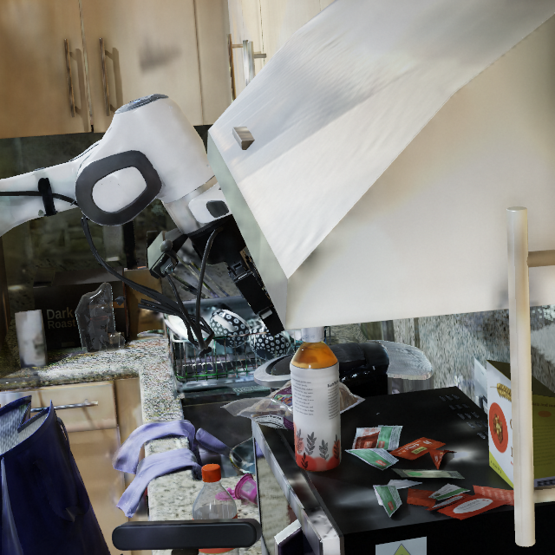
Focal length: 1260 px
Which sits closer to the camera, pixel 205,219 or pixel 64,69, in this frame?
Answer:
pixel 205,219
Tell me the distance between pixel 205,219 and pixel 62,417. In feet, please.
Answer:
5.9ft
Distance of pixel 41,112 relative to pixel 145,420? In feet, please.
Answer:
3.1ft
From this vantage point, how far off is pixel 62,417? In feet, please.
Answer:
10.8ft
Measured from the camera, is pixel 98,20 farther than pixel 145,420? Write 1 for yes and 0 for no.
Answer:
1
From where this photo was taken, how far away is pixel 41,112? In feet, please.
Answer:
10.9ft
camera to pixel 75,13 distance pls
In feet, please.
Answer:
10.8ft
